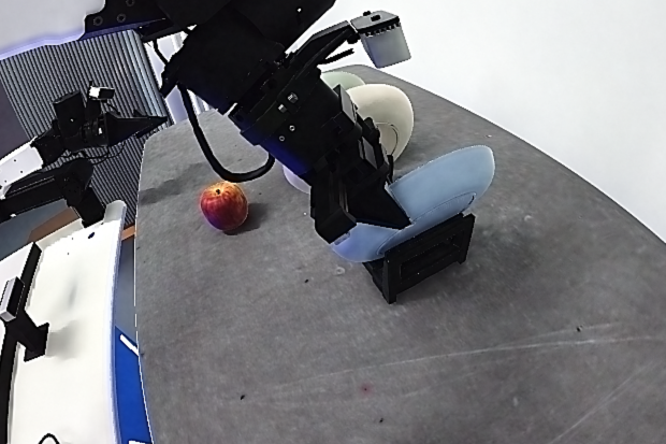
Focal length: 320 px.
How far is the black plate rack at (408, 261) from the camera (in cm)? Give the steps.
Real size: about 12.7 cm
Opposite edges: (375, 284), (471, 235)
Size in the image = sqrt((471 - 375)^2 + (284 - 235)^2) = 108 px
Depth = focal length * real size / size in the image = 320 * 12.7 / 108 = 37.6 cm
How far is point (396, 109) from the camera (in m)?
0.366
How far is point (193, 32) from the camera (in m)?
0.132
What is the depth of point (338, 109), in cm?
17.4
